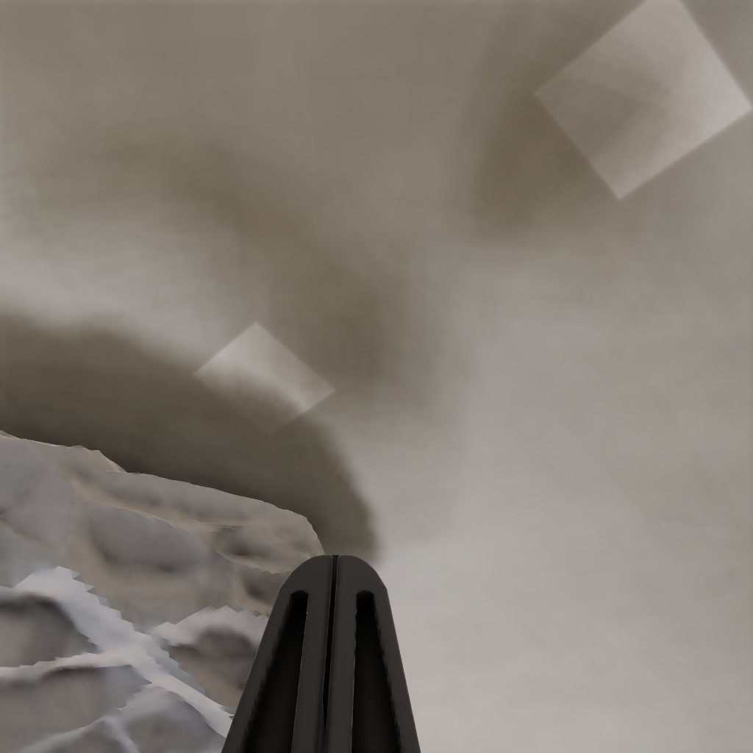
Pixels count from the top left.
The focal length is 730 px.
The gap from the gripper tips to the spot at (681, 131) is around nine centimetres.
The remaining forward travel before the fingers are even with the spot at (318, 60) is four centimetres.
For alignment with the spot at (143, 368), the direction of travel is left.
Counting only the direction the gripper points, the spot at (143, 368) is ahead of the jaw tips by five centimetres.
